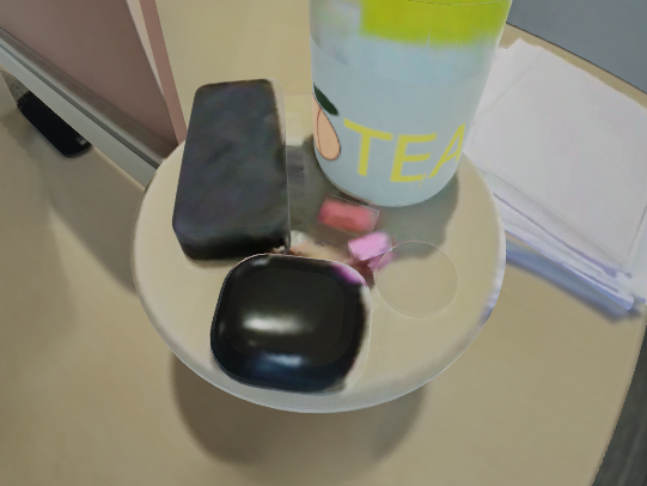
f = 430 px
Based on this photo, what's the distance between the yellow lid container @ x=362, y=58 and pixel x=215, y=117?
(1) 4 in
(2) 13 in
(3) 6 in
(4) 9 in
(1)
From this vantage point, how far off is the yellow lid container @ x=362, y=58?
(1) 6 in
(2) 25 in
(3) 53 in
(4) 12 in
(1)
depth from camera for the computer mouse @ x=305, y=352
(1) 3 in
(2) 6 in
(2)
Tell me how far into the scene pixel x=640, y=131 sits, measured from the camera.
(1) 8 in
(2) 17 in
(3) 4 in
(2)
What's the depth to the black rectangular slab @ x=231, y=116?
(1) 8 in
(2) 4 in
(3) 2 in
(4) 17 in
(1)
